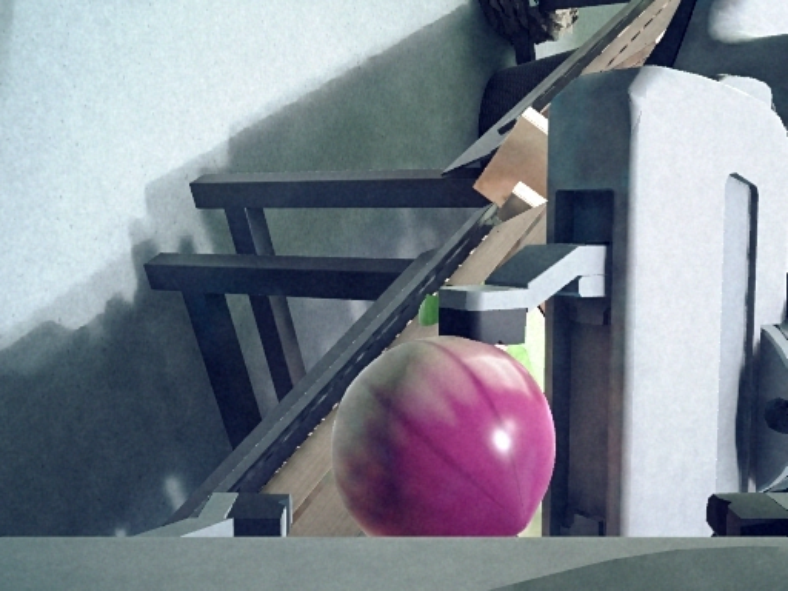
Q: How far laterally do the gripper fingers have to travel to be aligned with the onion at x=407, y=468 (centimetres)? Tell me briefly.
A: Best guess: 1.7 cm left.
Q: How much approach distance remains between the fingertips and the point at x=691, y=377 (centimetres)? Tell me briefly.
A: Roughly 9.1 cm ahead of the tips.
Q: Estimate how much forward motion is left before the fingertips draw even with the onion at x=407, y=468. Answer in centimetres. Tell me briefly.
A: Close to 3.4 cm.
Q: Is the point at x=733, y=467 still farther away than 23 cm along the line the tool tip is pointing? (yes/no)
A: no
Q: Need to know: does aligning with the point at x=721, y=316 require a leftward move of the jaws? (yes/no)
A: no
Q: How far to the left or right of where the gripper is pointing is the point at x=691, y=377 (centimetres)? Tell me briefly.
A: 6.5 cm right, roughly.
Q: how far is the onion at x=407, y=468 off the gripper line vertically in the hand cam
Answer in centimetres. Tell me briefly.
A: Should be 0.2 cm up.
Q: In the left-right direction, how far is the point at x=733, y=467 from the fingers (centimetres)? Tell me briefly.
A: Probably 8.4 cm right.
